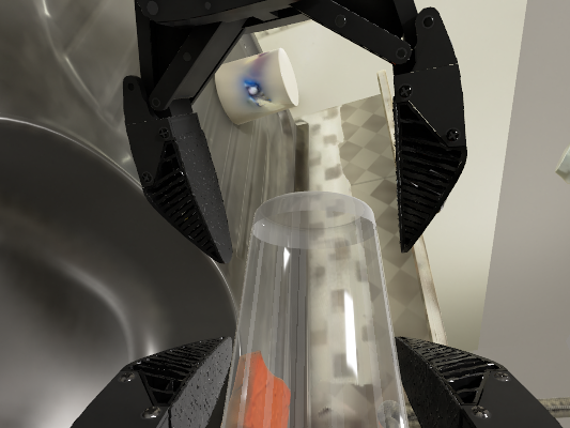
between the painted cup seen at <244, 80> and the spot at <400, 135> which is further from camera
=> painted cup seen at <244, 80>
Does the spot at <9, 231> sit beyond the 28 inches mark from the camera?
=> no
Camera-to-spot at <244, 171> range? Measure in inches. Digits only.
=> 19.3
